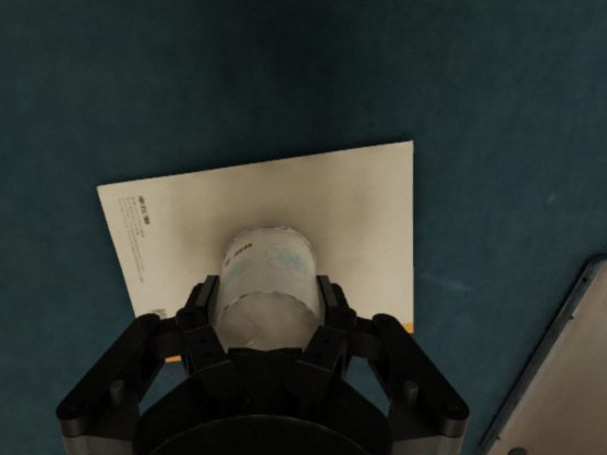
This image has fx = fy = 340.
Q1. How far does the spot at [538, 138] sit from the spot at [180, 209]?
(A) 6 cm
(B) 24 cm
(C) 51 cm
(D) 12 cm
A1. (B) 24 cm

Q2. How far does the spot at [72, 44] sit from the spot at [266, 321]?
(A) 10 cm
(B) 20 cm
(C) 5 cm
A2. (B) 20 cm

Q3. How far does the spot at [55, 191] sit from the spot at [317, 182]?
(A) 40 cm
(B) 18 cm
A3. (B) 18 cm

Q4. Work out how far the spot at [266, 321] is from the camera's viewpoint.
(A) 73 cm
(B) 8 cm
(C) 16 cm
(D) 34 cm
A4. (C) 16 cm

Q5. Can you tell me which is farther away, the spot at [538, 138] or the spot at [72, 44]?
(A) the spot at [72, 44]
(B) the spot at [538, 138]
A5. (B) the spot at [538, 138]

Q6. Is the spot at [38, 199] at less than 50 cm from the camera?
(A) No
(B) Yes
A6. (B) Yes

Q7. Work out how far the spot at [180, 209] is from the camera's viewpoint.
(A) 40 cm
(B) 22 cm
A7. (B) 22 cm

